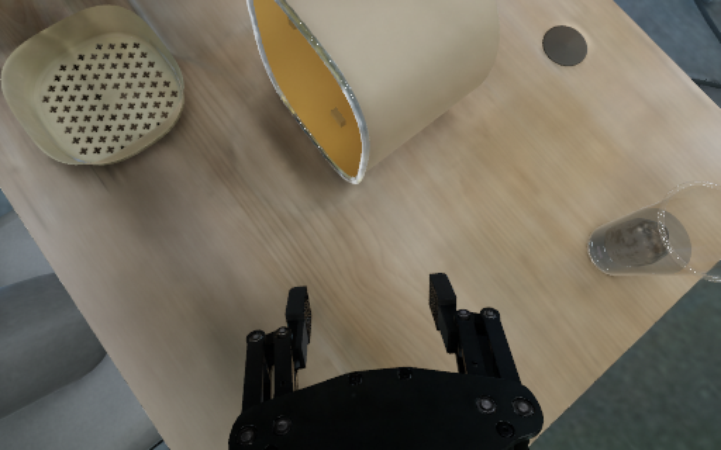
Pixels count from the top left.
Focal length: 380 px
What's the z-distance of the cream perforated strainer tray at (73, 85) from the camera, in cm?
~34.7 centimetres.
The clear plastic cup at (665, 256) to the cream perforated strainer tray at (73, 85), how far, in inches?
~19.8 inches.
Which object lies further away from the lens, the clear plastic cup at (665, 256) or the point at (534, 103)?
The point at (534, 103).
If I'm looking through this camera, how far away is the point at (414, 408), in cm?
~11.2 centimetres.
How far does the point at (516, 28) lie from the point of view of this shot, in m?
~0.393 metres.
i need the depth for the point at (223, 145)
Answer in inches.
~13.7 inches.
